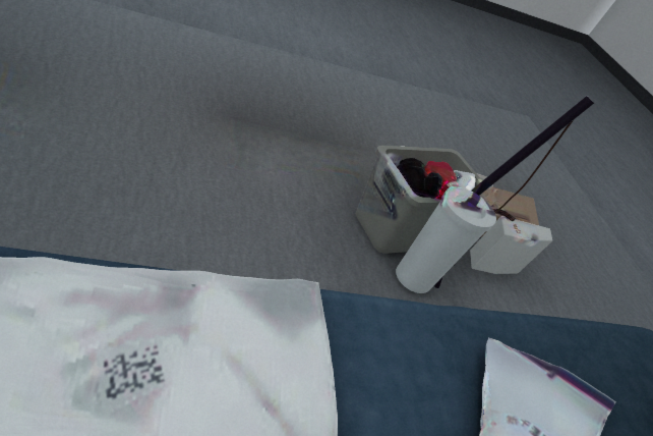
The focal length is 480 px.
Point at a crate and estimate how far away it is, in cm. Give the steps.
Pixel: (404, 180)
Edges: (374, 163), (465, 252)
Size in the image = √((465 - 374)² + (252 - 163)²) = 127 px
Actual size ≈ 41.7 cm
Depth = focal length · actual size / size in the image = 480 · 41.7 / 127 = 157.6 cm
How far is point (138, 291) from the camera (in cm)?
33.4
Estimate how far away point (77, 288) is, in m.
0.321
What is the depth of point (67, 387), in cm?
27.0
